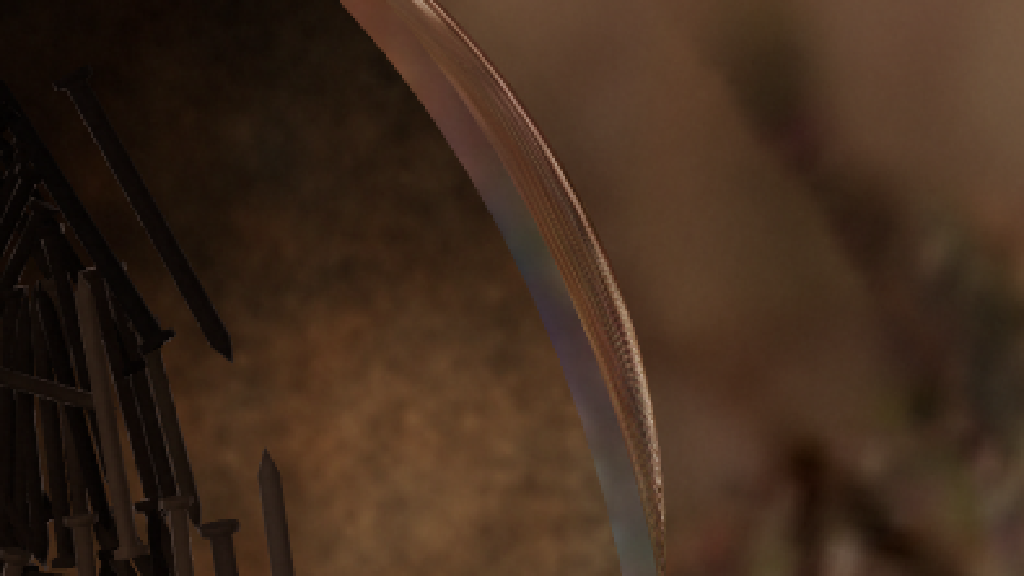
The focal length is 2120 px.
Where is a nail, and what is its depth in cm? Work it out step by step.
Pixel: (102, 136)
Edges: (70, 73), (214, 349)
Apparent size = √((214 − 70)² + (349 − 73)²) = 311 px
True size ≈ 2.1 cm
Distance from the camera = focal length × true size / apparent size = 2120 × 2.1 / 311 = 14.3 cm
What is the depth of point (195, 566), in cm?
14.9
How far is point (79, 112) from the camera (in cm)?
14.7
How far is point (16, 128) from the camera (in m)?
0.145
